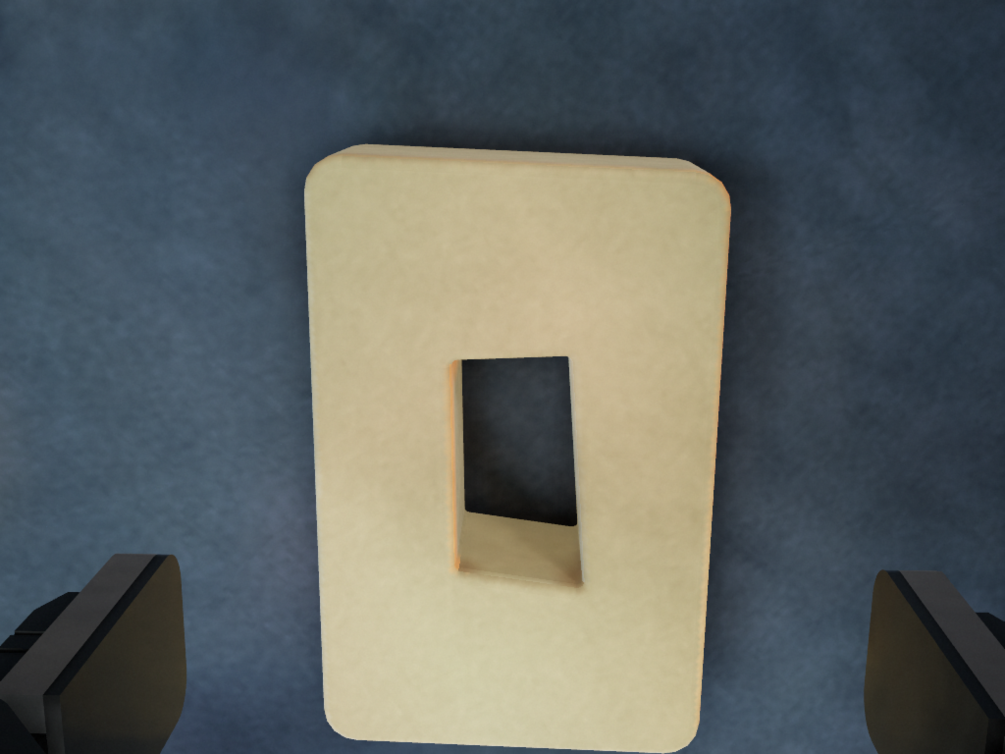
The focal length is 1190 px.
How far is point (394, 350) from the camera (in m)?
0.19
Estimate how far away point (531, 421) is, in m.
0.23
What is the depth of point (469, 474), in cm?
23.0
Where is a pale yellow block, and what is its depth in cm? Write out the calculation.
Position in the image: (398, 259)
Endpoints: (493, 746), (520, 151)
Size in the image = √((520 − 493)² + (746 − 151)²) = 596 px
True size ≈ 10.3 cm
Distance = focal length × true size / size in the image = 1190 × 10.3 / 596 = 20.6 cm
